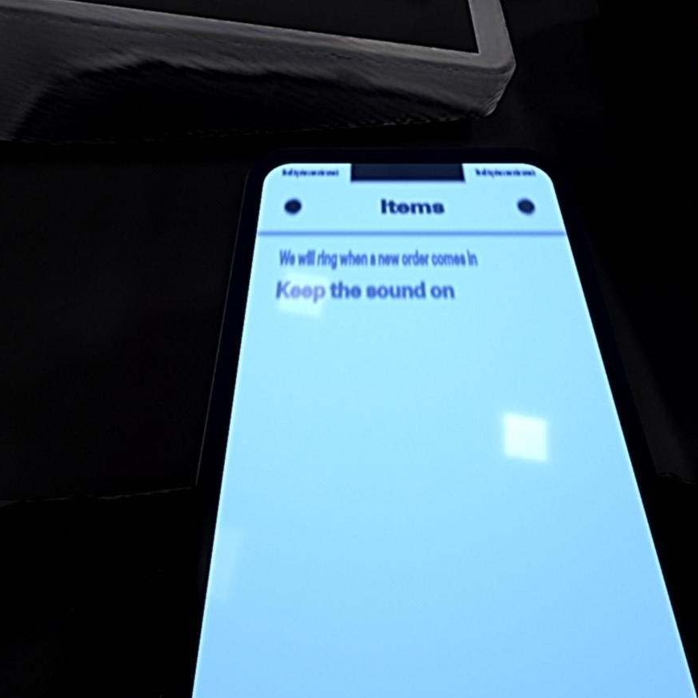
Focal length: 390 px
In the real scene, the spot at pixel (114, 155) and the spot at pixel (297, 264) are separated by 8.8cm, point to point.
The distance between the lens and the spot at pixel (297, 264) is 7.4cm.
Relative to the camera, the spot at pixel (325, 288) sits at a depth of 7.2cm.
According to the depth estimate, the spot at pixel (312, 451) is 6.4cm from the camera.
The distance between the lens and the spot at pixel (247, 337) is 7.0cm.
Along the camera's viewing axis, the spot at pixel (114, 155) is 11.5cm out.
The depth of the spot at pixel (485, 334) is 6.9cm.
